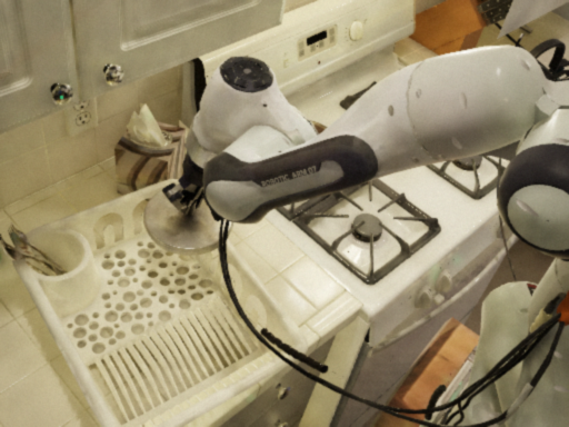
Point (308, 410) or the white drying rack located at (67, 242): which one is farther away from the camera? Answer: It's point (308, 410).
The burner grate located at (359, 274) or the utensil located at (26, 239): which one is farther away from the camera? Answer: It's the burner grate.
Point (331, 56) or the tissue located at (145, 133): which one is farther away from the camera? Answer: It's point (331, 56).
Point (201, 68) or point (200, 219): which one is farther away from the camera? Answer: It's point (201, 68).
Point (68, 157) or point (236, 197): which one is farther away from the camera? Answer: It's point (68, 157).
